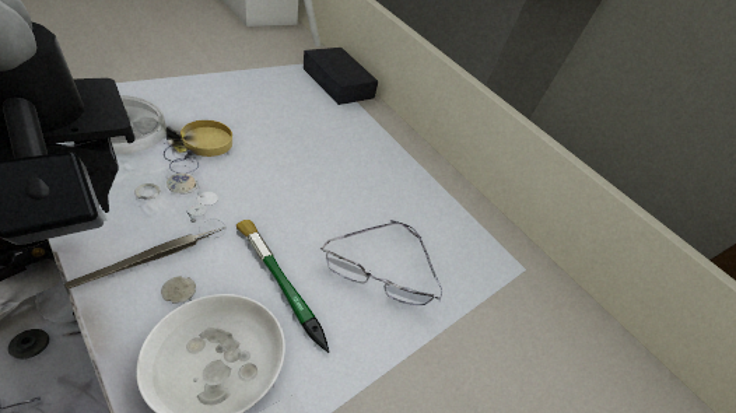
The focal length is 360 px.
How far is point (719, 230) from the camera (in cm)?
145.8
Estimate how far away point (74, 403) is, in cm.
40.6
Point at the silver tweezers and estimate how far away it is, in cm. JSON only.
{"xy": [142, 258], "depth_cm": 33.8}
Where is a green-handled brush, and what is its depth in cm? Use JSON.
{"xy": [267, 259], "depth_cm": 36.9}
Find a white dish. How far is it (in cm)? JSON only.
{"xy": [202, 380], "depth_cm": 28.6}
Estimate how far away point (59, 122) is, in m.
0.234
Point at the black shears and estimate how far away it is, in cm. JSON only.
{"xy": [0, 275], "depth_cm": 44.3}
